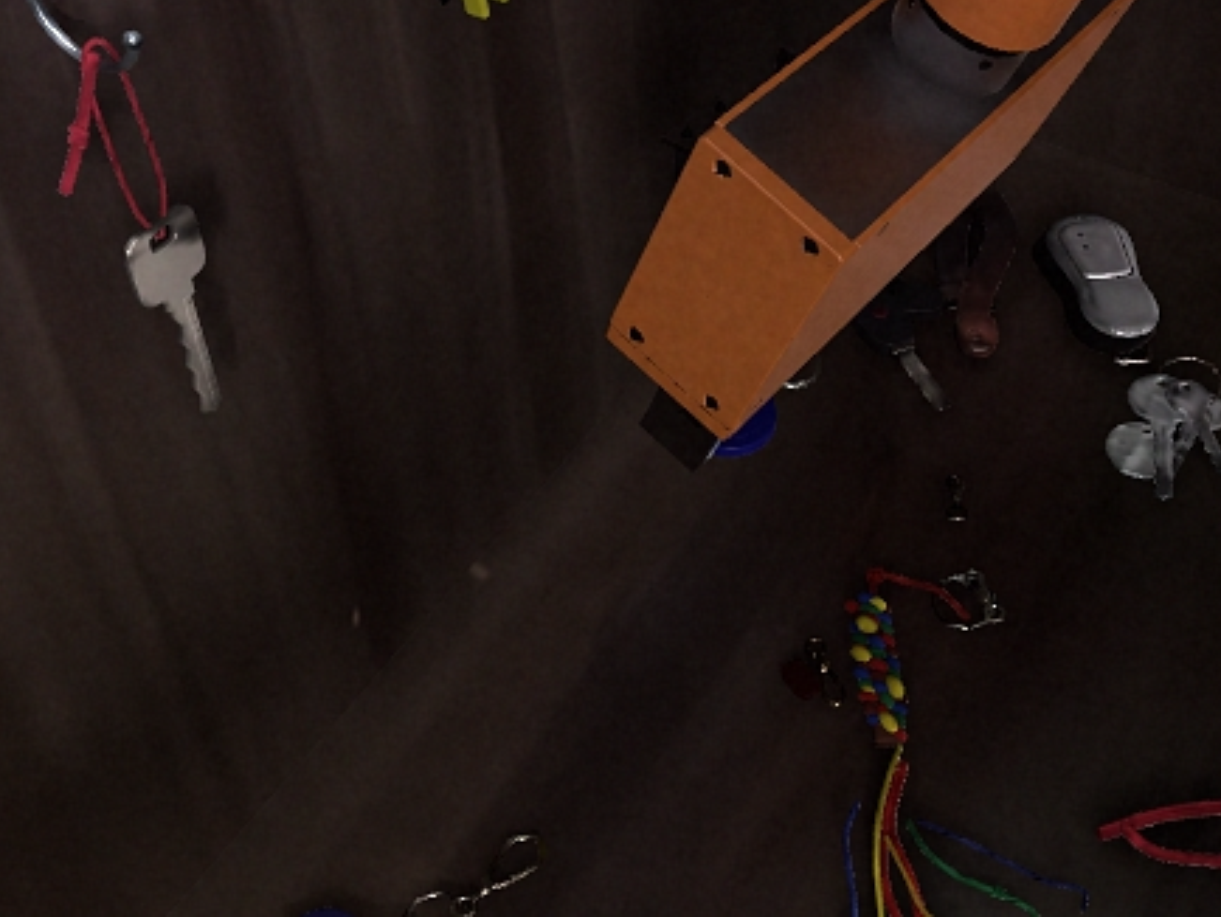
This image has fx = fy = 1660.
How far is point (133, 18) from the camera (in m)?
0.401
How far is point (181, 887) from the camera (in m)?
0.561
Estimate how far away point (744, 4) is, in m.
0.706
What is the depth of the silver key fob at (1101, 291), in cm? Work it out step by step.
True size ≈ 4.1 cm
Endpoints: (1063, 312), (1139, 272)
Size in pixels = √((1139 − 1063)² + (312 − 272)²) = 86 px
Depth = focal length × true size / size in pixels = 1660 × 4.1 / 86 = 79.1 cm
